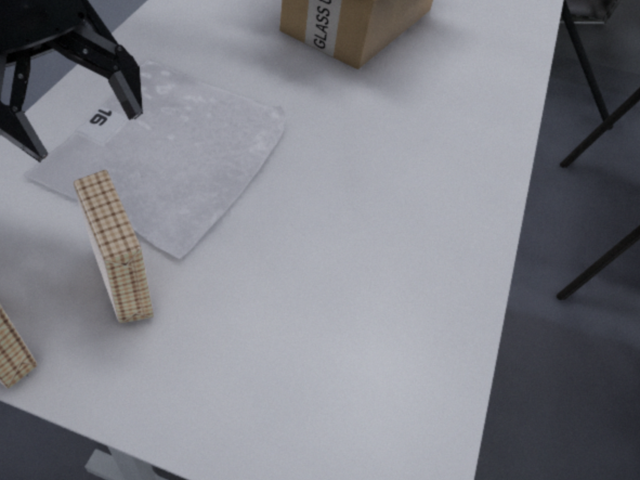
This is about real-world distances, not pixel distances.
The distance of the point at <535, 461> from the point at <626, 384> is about 1.1ft.
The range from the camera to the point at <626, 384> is 4.8ft.
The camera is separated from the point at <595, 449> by 4.4ft.
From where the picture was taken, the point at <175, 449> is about 1.5ft away.
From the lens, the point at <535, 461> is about 4.3ft away.
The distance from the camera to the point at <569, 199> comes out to 6.1ft.
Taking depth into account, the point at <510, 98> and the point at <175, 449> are 2.1ft apart.
